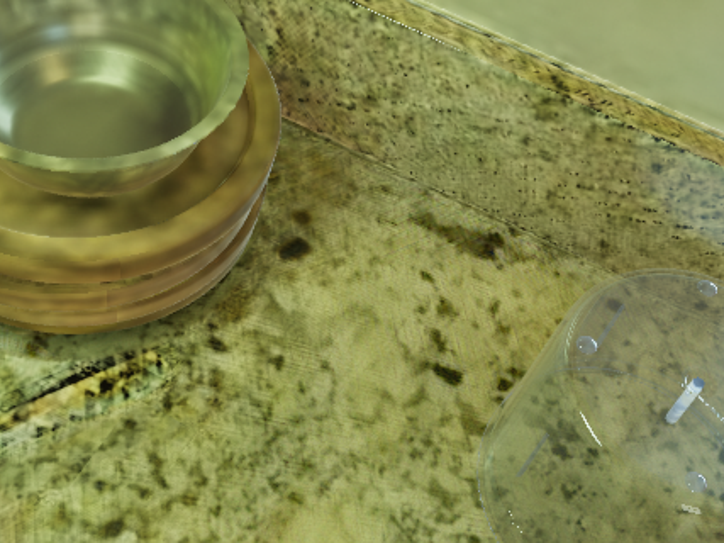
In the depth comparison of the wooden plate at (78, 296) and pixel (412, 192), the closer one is the wooden plate at (78, 296).
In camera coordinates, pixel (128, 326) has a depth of 53.0 cm.
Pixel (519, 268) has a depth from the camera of 59.6 cm.
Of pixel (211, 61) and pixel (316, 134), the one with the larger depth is pixel (316, 134).
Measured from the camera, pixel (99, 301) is 48.3 cm away.
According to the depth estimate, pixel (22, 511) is 47.1 cm from the camera.
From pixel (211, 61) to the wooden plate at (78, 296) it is 12.2 cm.
